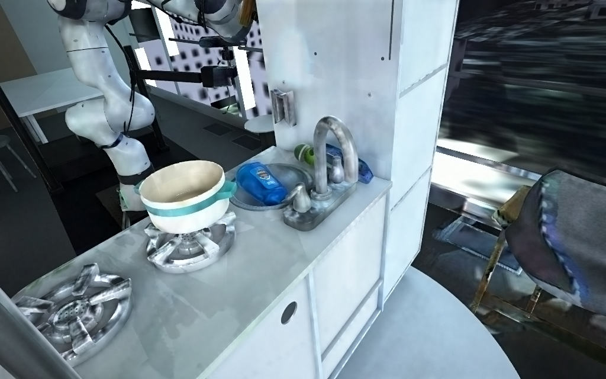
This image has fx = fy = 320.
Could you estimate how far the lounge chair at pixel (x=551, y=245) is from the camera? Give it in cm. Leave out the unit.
112.1

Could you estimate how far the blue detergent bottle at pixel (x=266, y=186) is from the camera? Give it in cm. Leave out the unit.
59.7

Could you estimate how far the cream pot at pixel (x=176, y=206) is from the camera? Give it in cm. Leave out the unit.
43.8

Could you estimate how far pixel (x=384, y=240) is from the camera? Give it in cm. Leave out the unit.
67.5

